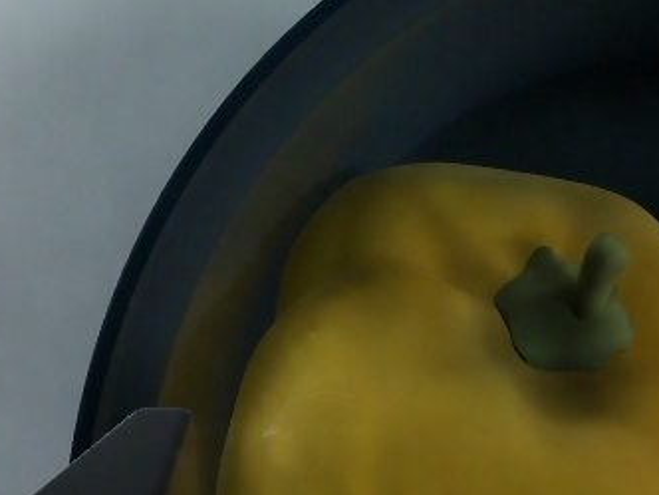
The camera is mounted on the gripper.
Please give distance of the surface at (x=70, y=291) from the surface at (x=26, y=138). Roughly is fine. 3 cm
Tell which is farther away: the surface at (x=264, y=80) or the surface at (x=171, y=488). the surface at (x=264, y=80)
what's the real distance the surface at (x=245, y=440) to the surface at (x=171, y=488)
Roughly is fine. 6 cm
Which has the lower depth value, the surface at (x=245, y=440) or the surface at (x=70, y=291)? the surface at (x=245, y=440)
